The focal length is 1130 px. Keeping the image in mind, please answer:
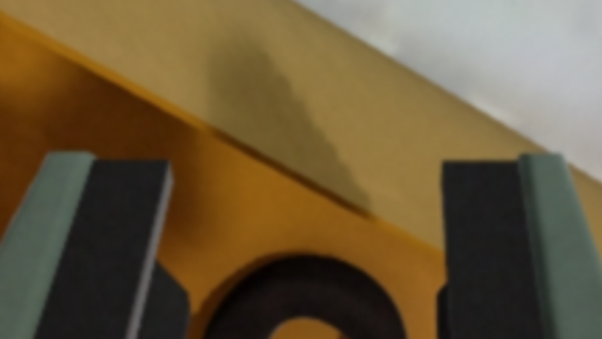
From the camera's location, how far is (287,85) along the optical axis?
17.7 centimetres

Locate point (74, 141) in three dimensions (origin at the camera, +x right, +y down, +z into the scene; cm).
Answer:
(-4.4, -0.6, 22.4)

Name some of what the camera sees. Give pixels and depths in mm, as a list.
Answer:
- thick dark ring (267, 292): 224 mm

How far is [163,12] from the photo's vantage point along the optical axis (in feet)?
0.571

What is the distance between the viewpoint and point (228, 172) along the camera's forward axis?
0.225 metres

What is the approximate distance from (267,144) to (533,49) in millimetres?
73

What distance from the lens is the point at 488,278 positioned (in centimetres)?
9.8

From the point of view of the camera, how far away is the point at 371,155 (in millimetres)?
174

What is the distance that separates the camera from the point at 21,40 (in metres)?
0.215

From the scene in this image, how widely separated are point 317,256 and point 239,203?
0.019 meters

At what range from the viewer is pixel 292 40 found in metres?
0.193

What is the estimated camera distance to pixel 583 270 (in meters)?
0.096

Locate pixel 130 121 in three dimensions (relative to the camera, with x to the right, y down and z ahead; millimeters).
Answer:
(-33, -9, 221)

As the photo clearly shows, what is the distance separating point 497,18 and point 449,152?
31 millimetres
